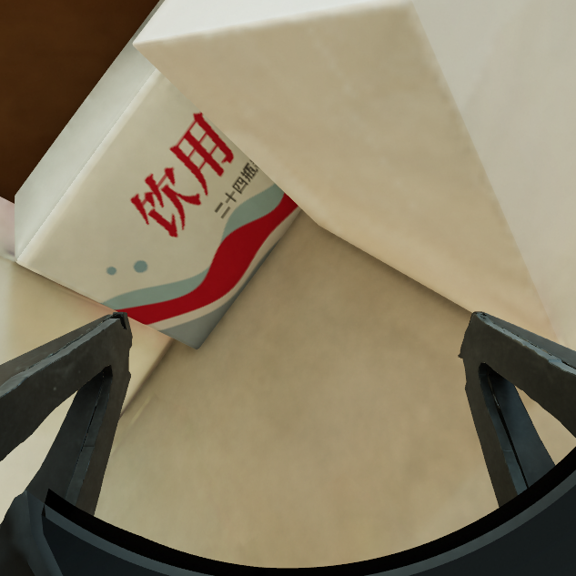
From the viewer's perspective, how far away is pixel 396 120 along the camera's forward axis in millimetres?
101

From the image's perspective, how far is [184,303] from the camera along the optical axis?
388 mm

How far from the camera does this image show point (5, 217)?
0.415 metres

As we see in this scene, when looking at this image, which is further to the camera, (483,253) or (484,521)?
(483,253)

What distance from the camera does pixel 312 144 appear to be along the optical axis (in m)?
0.166

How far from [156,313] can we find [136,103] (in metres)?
0.188

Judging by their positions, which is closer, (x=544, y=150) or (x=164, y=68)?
(x=544, y=150)

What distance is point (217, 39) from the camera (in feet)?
0.442

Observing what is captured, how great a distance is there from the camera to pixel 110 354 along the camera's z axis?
0.309 ft

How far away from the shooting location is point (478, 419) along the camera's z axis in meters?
0.097

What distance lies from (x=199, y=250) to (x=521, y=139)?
0.311m

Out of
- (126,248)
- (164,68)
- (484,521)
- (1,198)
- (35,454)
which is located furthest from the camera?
(1,198)

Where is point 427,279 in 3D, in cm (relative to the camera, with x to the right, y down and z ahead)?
(9.2, -0.6, 25.5)

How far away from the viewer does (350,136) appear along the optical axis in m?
0.130

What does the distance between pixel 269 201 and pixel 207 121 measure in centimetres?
9.7

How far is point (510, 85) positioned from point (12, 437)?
12.1 centimetres

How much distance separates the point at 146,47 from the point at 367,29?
0.631 ft

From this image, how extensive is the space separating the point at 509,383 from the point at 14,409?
0.102 meters

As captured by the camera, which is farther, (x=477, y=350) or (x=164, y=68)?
(x=164, y=68)

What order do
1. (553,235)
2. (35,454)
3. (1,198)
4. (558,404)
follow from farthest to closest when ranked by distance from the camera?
(1,198) > (35,454) > (553,235) > (558,404)

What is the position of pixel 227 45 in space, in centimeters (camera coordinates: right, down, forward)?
(-2.1, -8.6, 13.3)

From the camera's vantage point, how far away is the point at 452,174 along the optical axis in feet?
0.347

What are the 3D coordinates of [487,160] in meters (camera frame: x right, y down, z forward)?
(0.050, -0.032, 0.095)
